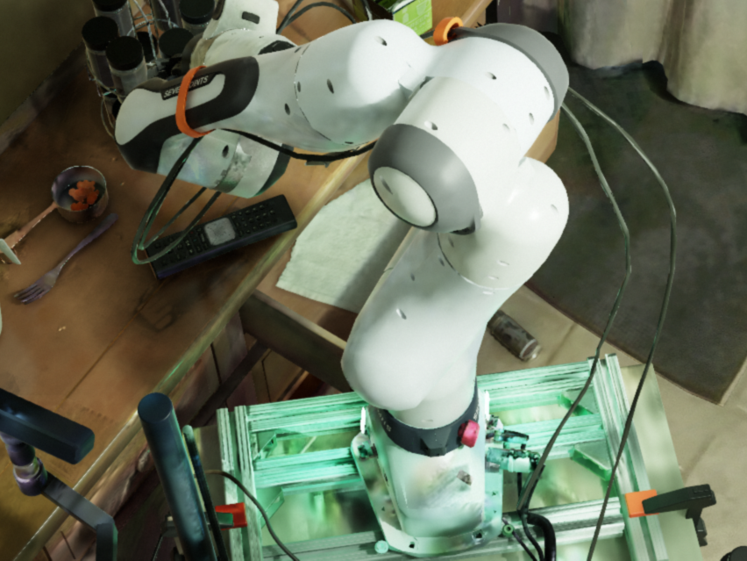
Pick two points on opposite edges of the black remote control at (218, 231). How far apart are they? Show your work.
Real size ≈ 4.8 cm
Opposite edges: (214, 218), (226, 252)
Size in the image = √((226 - 214)² + (252 - 218)²) = 36 px
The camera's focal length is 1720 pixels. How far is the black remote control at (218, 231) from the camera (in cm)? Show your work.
Distance = focal length · real size / size in the image = 1720 · 4.8 / 36 = 229.3 cm
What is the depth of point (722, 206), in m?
3.250
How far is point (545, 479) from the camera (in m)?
2.128
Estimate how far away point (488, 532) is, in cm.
203.4
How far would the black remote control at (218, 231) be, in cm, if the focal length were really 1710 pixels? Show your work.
Distance = focal length · real size / size in the image = 1710 · 4.8 / 36 = 228.0 cm
